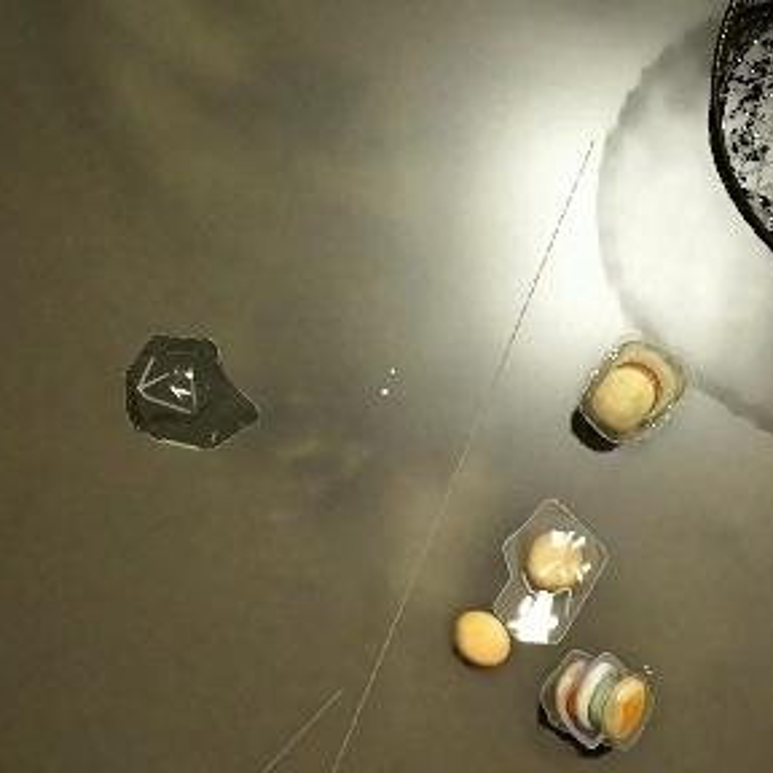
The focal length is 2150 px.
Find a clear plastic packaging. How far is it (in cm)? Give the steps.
Pixel: (167, 385)
Opposite edges: (147, 343), (213, 447)
Size in the image = √((213 − 147)² + (447 − 343)²) = 123 px
True size ≈ 4.9 cm
Depth = focal length × true size / size in the image = 2150 × 4.9 / 123 = 85.7 cm
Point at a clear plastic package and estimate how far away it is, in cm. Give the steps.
Pixel: (554, 581)
Opposite edges: (510, 630), (575, 518)
Size in the image = √((575 − 510)² + (630 − 518)²) = 129 px
True size ≈ 5.2 cm
Depth = focal length × true size / size in the image = 2150 × 5.2 / 129 = 86.7 cm
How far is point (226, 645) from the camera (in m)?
0.841
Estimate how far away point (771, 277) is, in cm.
88.3
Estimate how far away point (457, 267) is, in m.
0.869
